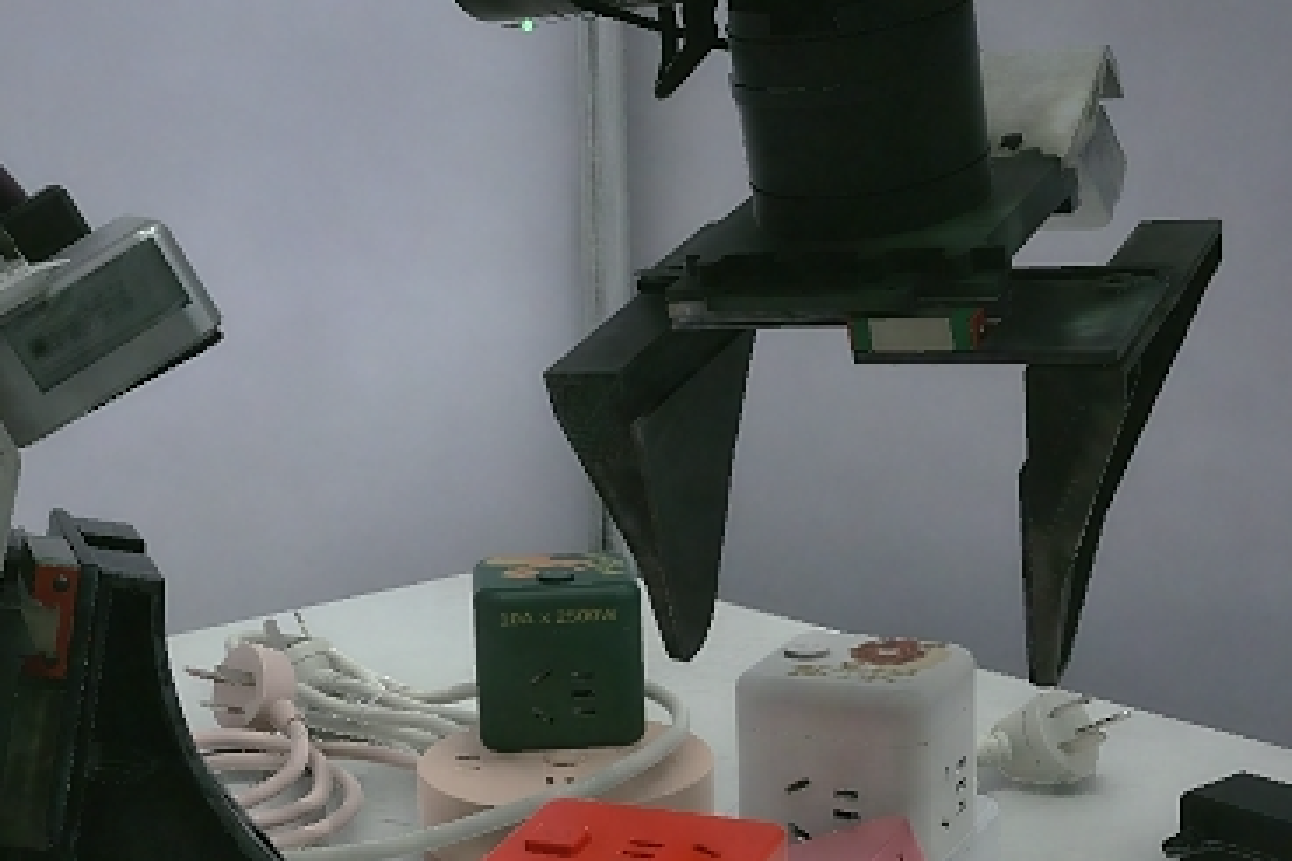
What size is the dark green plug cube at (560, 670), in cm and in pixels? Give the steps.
True span ≈ 7.2 cm
Endpoints: (554, 553), (564, 748)
Span in the image = sqrt((564 - 554)^2 + (748 - 553)^2) = 195 px
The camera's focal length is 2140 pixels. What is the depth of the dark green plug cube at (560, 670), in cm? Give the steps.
Depth = focal length * true span / span in the image = 2140 * 7.2 / 195 = 79.0 cm
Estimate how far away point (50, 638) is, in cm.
35.9
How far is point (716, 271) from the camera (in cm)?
49.5
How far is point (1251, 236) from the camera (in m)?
0.870
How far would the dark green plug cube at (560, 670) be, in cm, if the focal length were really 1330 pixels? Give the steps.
Depth = focal length * true span / span in the image = 1330 * 7.2 / 195 = 49.1 cm
